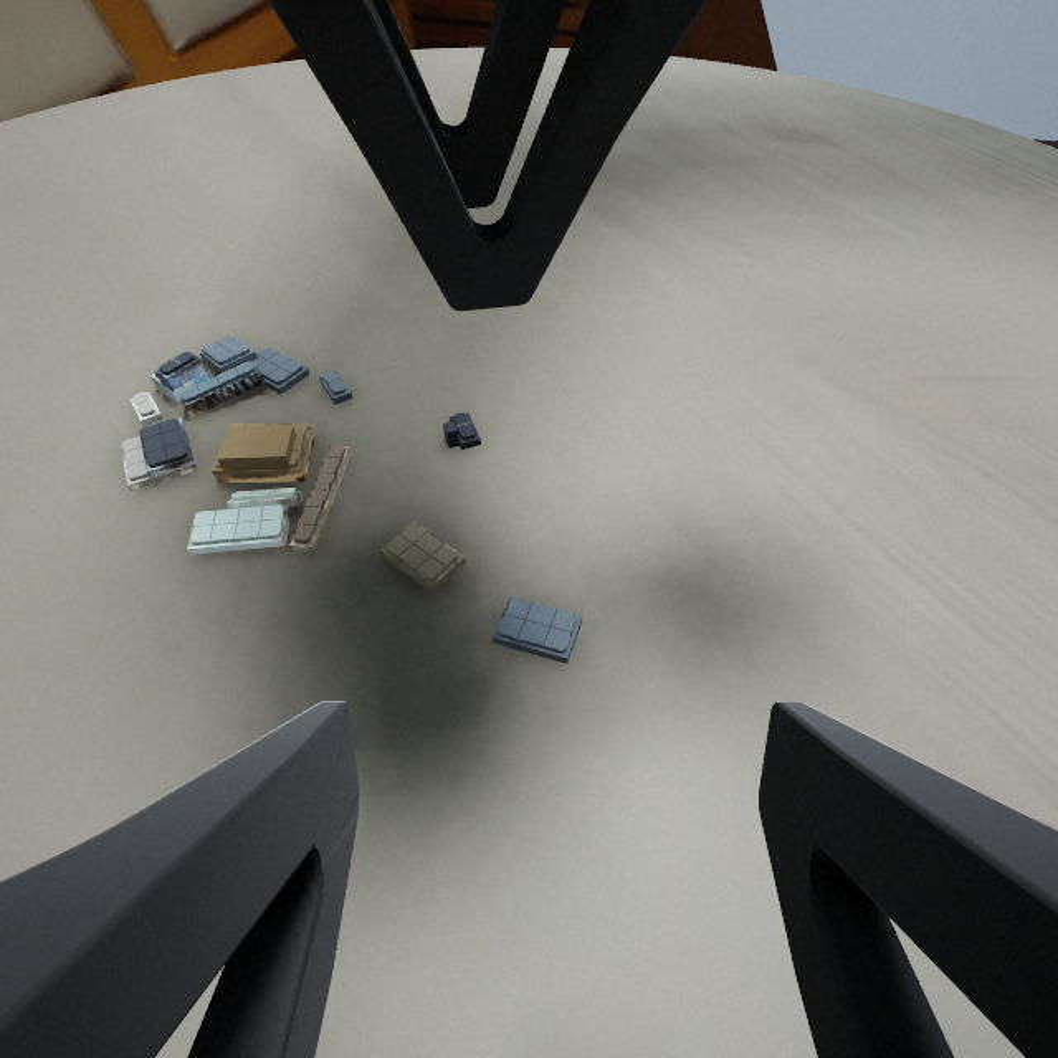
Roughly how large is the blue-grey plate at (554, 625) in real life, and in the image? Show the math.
Real size ≈ 2.4 cm
Edges: (499, 618), (575, 640)
Size in pixels = √((575 − 499)² + (640 − 618)²) = 79 px
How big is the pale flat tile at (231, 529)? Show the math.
Real size ≈ 3.2 cm
Edges: (192, 533), (289, 524)
Size in pixels = √((289 − 192)² + (533 − 524)²) = 97 px
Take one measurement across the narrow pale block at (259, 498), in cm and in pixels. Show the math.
Real size ≈ 2.4 cm
Edges: (230, 499), (302, 497)
Size in pixels = √((302 − 230)² + (499 − 497)²) = 72 px
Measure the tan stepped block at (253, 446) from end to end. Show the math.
Real size ≈ 2.6 cm
Edges: (219, 448), (294, 445)
Size in pixels = √((294 − 219)² + (448 − 445)²) = 75 px
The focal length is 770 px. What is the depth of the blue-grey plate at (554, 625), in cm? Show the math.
Depth = focal length × real size / size in pixels = 770 × 2.4 / 79 = 23.4 cm
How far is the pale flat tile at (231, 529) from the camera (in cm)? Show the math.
Depth = focal length × real size / size in pixels = 770 × 3.2 / 97 = 25.4 cm
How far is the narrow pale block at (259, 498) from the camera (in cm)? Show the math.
Depth = focal length × real size / size in pixels = 770 × 2.4 / 72 = 25.7 cm
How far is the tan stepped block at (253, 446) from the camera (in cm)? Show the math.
Depth = focal length × real size / size in pixels = 770 × 2.6 / 75 = 26.7 cm
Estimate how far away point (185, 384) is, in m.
0.30
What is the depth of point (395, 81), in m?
0.10
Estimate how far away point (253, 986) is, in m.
0.06
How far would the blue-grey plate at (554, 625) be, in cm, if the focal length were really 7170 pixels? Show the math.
Depth = focal length × real size / size in pixels = 7170 × 2.4 / 79 = 217.8 cm
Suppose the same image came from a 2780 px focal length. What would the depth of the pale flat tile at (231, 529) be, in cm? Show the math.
Depth = focal length × real size / size in pixels = 2780 × 3.2 / 97 = 91.7 cm
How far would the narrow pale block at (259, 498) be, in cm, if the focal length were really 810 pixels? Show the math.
Depth = focal length × real size / size in pixels = 810 × 2.4 / 72 = 27.0 cm
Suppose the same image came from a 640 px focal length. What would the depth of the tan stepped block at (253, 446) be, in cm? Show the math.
Depth = focal length × real size / size in pixels = 640 × 2.6 / 75 = 22.2 cm
